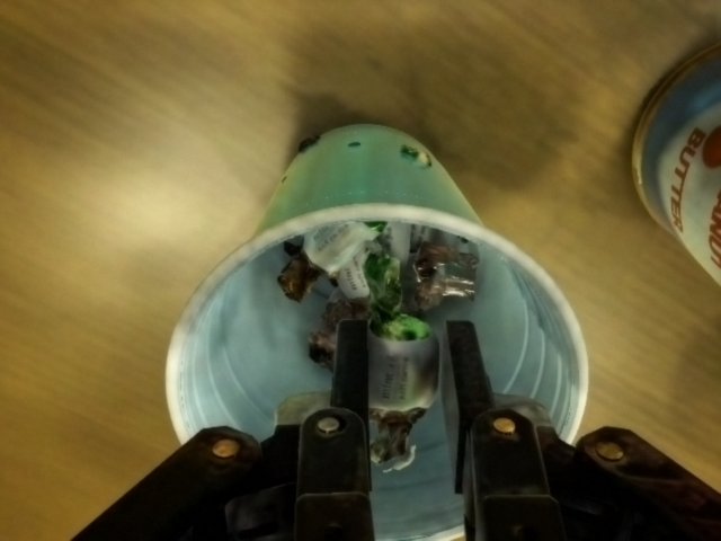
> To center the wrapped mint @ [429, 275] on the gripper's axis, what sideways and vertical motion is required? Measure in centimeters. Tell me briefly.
You'd move 1.2 centimetres to the right and 1.0 centimetres down.
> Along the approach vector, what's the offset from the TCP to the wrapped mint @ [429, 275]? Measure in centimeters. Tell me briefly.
About 5.9 centimetres.
